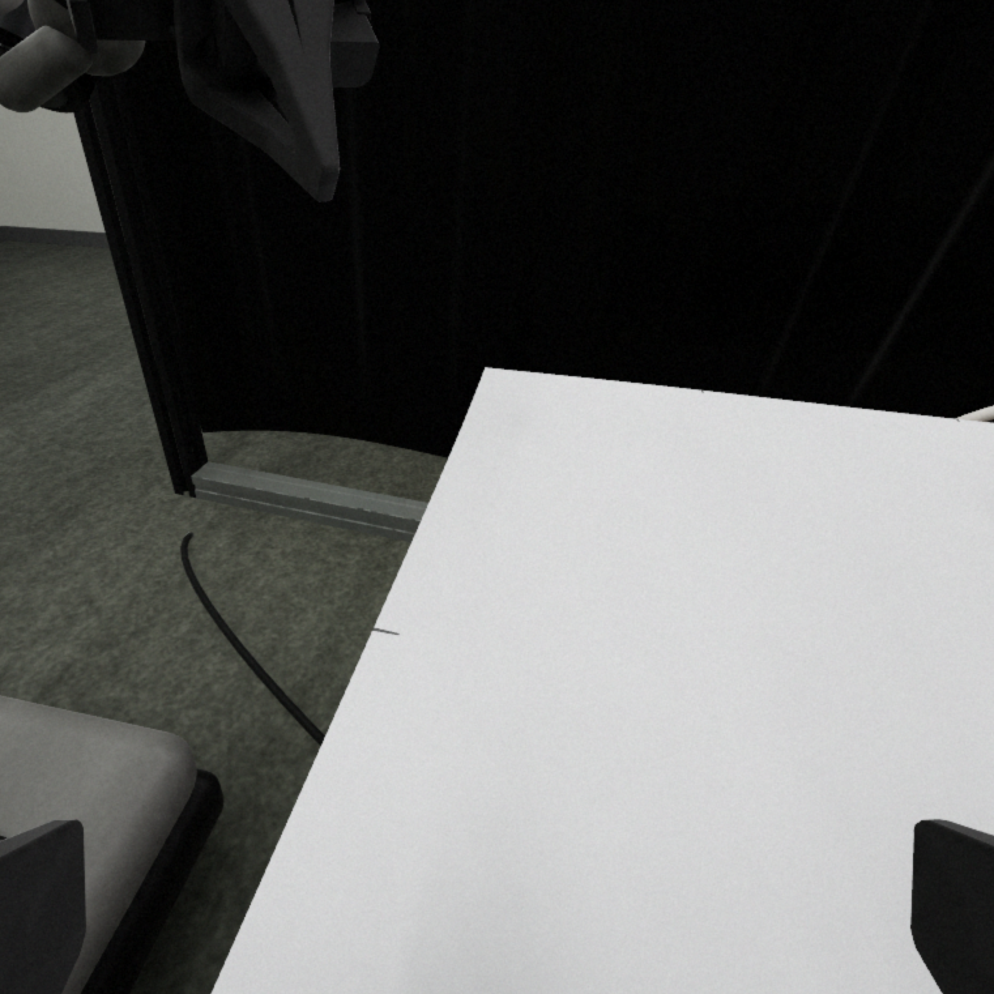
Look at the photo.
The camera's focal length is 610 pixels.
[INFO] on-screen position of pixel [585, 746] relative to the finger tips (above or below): above
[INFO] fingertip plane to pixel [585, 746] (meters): 0.096
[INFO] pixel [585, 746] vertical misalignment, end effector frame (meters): down: 0.043
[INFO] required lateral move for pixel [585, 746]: right
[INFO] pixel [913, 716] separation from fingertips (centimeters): 16.9
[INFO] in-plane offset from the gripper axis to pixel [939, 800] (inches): right: 4.7, then down: 1.9
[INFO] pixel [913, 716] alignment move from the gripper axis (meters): right: 0.127, then down: 0.039
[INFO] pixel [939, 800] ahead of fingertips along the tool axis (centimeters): 8.4
